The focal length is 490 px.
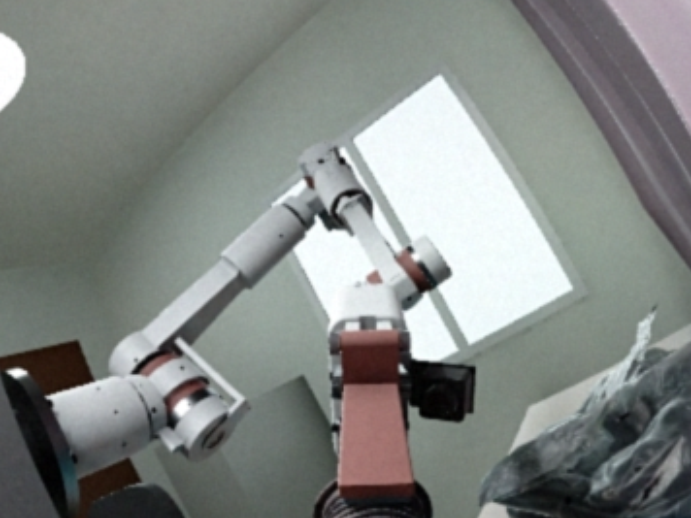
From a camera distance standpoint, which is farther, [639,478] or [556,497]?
[556,497]

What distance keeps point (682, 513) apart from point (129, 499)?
98.9 centimetres

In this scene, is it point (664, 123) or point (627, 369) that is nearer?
point (664, 123)

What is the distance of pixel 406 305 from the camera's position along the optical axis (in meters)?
0.433

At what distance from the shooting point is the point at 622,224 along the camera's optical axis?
66.15 inches

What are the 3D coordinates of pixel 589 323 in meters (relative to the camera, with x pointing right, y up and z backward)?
(0.958, -0.248, -1.766)

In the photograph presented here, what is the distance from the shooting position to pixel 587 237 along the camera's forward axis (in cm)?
175.2

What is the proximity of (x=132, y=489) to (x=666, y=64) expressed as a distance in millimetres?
1082

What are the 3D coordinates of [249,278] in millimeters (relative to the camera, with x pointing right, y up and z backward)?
(-130, -26, -660)

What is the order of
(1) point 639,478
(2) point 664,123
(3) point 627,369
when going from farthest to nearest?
(3) point 627,369
(2) point 664,123
(1) point 639,478

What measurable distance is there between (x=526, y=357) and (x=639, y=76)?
1.582 metres

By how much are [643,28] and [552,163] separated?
1.701 m

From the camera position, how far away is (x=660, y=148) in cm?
58.2

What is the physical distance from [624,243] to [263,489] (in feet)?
5.702

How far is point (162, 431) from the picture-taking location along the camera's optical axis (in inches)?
20.30

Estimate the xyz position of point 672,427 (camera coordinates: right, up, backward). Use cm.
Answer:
(33.0, -16.9, -40.1)

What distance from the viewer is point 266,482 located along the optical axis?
1.878 meters

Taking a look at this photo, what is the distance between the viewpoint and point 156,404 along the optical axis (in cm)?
51.4

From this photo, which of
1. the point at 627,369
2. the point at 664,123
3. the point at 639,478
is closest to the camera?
the point at 639,478

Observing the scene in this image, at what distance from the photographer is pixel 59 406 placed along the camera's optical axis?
42.1 cm

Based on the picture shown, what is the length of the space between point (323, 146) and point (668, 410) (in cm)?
58.0

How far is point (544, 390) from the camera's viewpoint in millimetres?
1867
